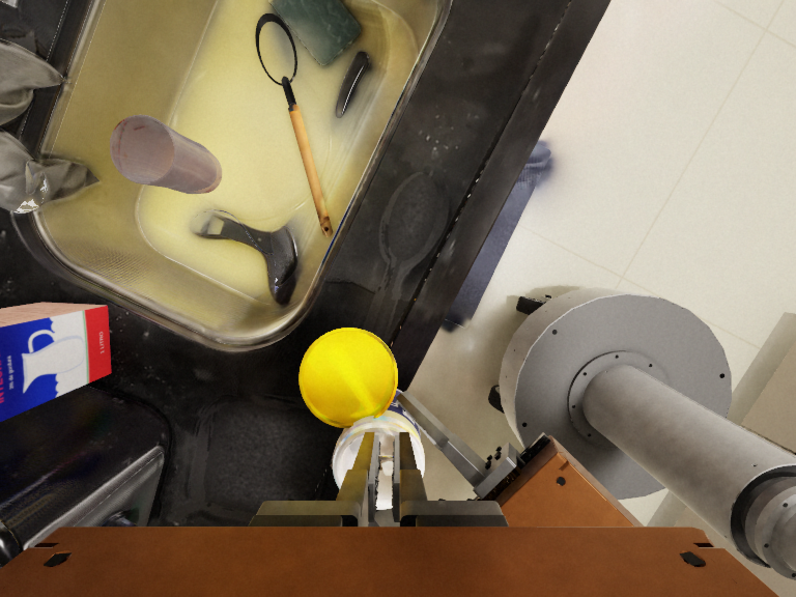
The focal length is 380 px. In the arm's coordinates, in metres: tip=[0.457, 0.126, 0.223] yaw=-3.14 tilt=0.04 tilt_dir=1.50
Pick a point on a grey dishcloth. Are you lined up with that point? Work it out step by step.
Grey dishcloth: at (17, 173)
Where the gripper would land: (393, 336)
Gap right in the image ≈ -0.357 m
Gap up in the image ≈ 0.160 m
Image right, in the arm's axes = (cos(yaw), sin(yaw)) = (cos(-3.14), sin(-3.14)) = (-1.000, -0.002)
Image up, in the arm's axes = (-sin(yaw), cos(yaw)) = (0.002, -1.000)
Move = gap right × image right + gap up × image up = -0.357 × (-1.000, -0.002) + 0.160 × (0.002, -1.000) = (0.357, -0.159) m
Goal = tip + move = (0.457, 0.126) + (0.357, -0.159) = (0.814, -0.033) m
Length of the move = √(0.357² + (-0.159)²) = 0.391 m
Lined up (within 0.02 m)? 0.391 ≥ 0.02, so no
